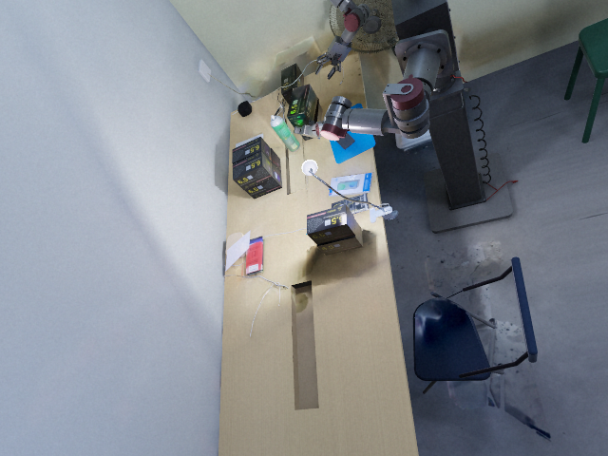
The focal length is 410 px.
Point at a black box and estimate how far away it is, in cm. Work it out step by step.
Position in the image: (246, 179)
Edge pixels: (232, 180), (270, 162)
Size in the image = √((270 - 232)² + (180 - 162)²) = 42 px
Physical size ≈ 20.9 cm
Distance = focal length × physical size / size in the image = 410 × 20.9 / 42 = 204.0 cm
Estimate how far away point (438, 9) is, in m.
1.28
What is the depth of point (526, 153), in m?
2.31
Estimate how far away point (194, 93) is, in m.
2.23
